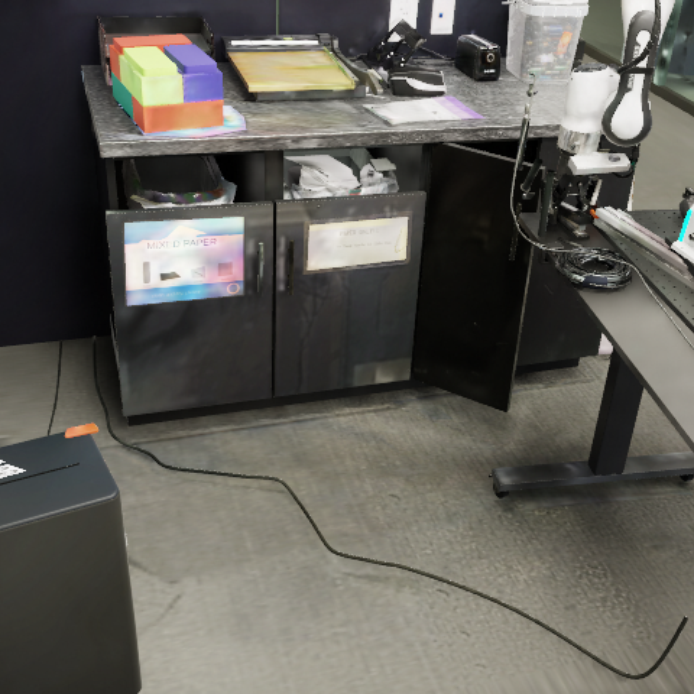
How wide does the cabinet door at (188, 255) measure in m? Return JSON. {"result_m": 0.40}
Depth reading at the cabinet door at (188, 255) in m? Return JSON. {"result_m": 2.47}
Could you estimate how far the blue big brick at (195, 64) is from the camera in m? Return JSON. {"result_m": 2.30}
